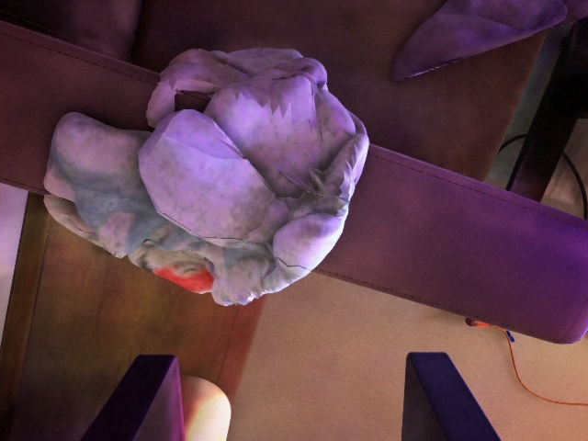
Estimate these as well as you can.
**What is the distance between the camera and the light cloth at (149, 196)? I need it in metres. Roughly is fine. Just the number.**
0.27

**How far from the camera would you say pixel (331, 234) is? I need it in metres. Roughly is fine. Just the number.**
0.23

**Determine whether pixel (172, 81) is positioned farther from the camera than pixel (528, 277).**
no

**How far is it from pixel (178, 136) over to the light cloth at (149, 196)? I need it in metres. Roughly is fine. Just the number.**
0.05

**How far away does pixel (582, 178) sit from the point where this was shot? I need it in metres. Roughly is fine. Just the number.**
1.01

